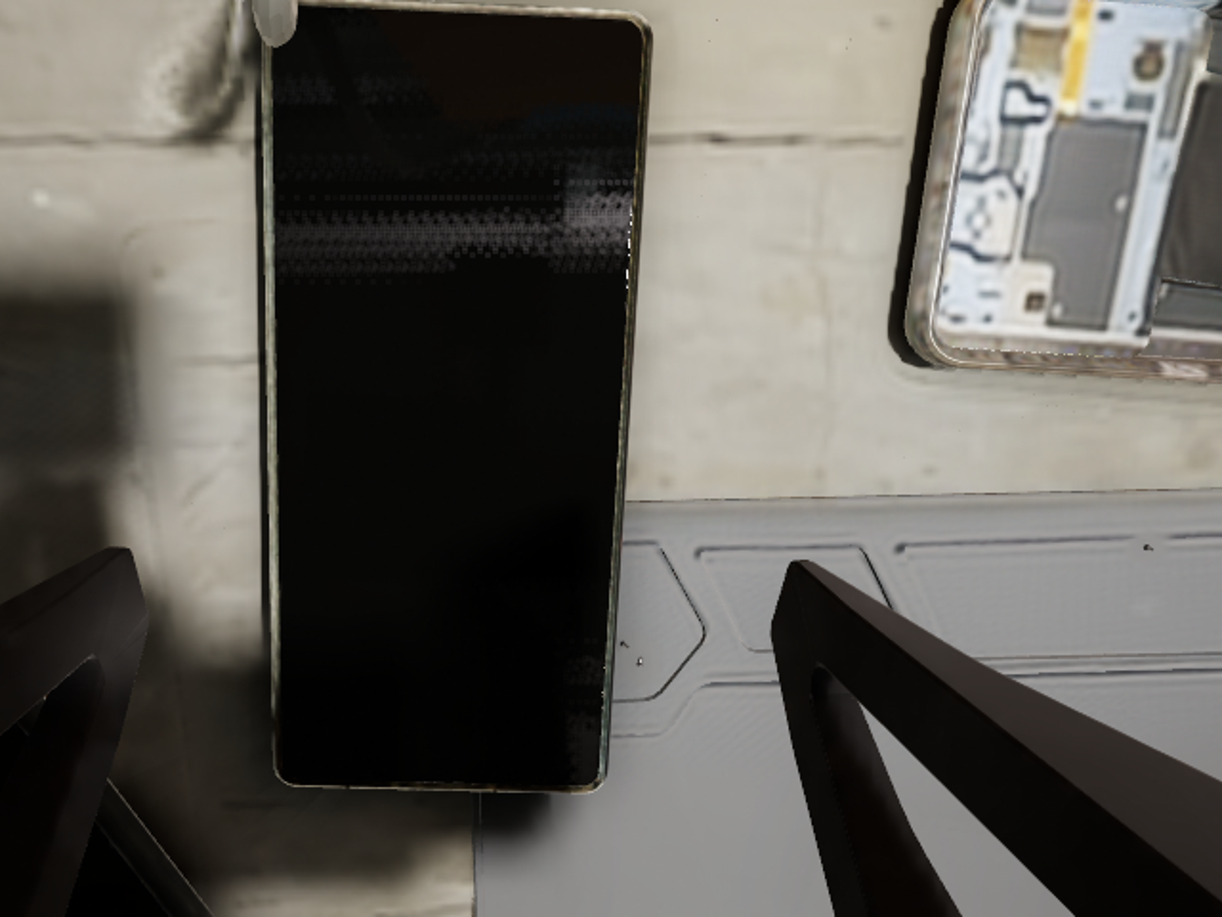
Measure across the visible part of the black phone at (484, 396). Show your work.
True span ≈ 7.6 cm
Edge pixels: (267, 391), (631, 400)
Span in pixels = sqrt((631 - 267)^2 + (400 - 391)^2) = 364 px
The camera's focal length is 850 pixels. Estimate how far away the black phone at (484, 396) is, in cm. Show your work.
Depth = focal length * true span / span in pixels = 850 * 7.6 / 364 = 17.7 cm
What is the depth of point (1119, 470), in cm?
19.9
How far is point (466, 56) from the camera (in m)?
0.165
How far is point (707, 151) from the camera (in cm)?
18.2
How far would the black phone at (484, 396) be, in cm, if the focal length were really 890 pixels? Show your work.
Depth = focal length * true span / span in pixels = 890 * 7.6 / 364 = 18.6 cm
